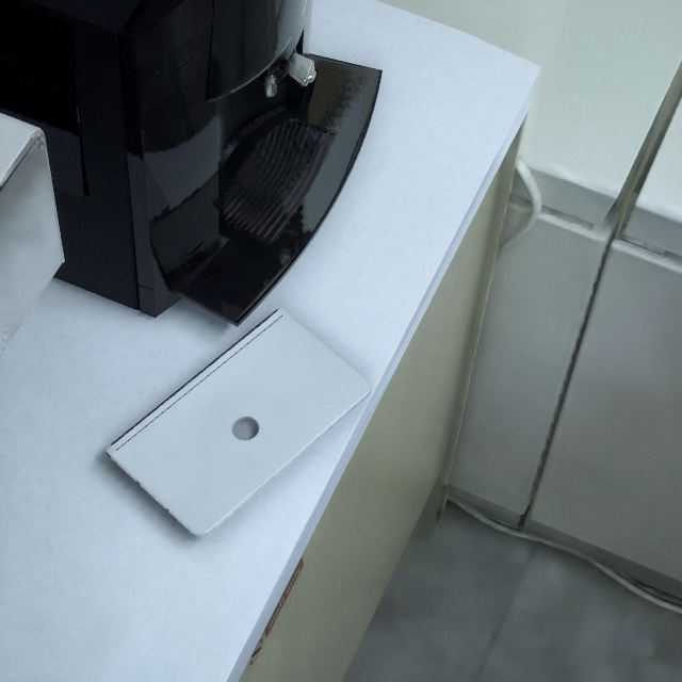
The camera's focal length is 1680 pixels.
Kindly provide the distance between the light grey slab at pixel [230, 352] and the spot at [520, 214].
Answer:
0.46 metres
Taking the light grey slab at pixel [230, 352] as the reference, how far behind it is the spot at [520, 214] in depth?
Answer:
0.36 metres
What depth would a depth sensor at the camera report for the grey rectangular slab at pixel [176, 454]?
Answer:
1.19 metres
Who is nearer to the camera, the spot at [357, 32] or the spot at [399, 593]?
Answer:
The spot at [357, 32]
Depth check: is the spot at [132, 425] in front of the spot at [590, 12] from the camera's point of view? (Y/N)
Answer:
Y
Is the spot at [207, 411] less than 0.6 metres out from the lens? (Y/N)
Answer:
N
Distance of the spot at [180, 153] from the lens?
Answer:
1.15 metres
